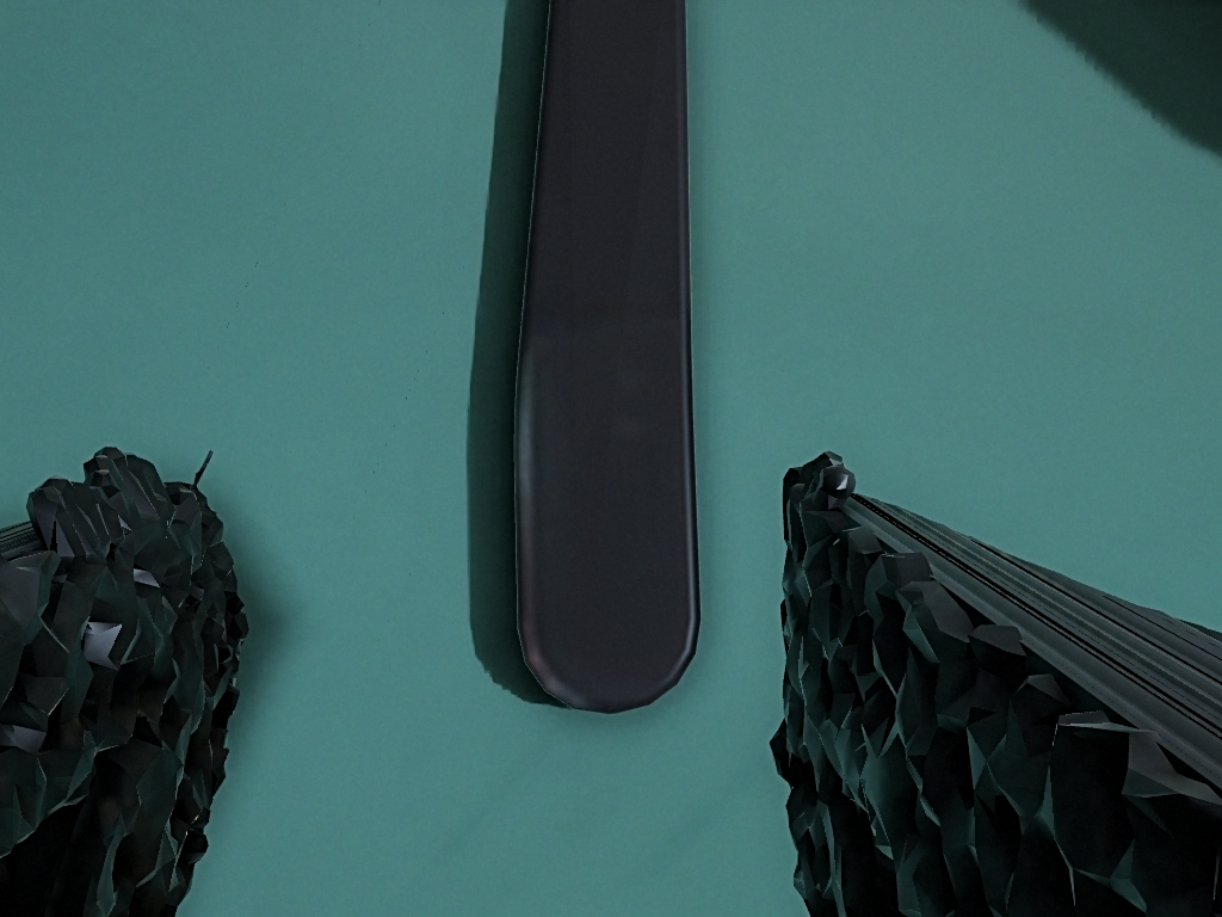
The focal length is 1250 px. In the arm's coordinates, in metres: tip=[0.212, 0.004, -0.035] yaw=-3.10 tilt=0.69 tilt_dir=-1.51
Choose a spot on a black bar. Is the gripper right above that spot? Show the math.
Black bar: pixel (609, 558)
Going straight down, the gripper lands at: (547, 615)
Error right in the picture ~ 0.006 m
Error up in the picture ~ 0.006 m
Picture right, in the arm's axes = (cos(yaw), sin(yaw)) = (cos(-3.10), sin(-3.10)) = (-0.999, -0.042)
Picture up, in the arm's axes = (-sin(yaw), cos(yaw)) = (0.042, -0.999)
Move = error right * picture right + error up * picture up = 0.006 * (-0.999, -0.042) + 0.006 * (0.042, -0.999) = (-0.006, -0.006) m
New position = tip + move = (0.212, 0.004) + (-0.006, -0.006) = (0.206, -0.002) m
Length of the move = sqrt((-0.006)**2 + (-0.006)**2) = 0.008 m
Lined up (within 0.02 m)? 0.008 < 0.02, so yes
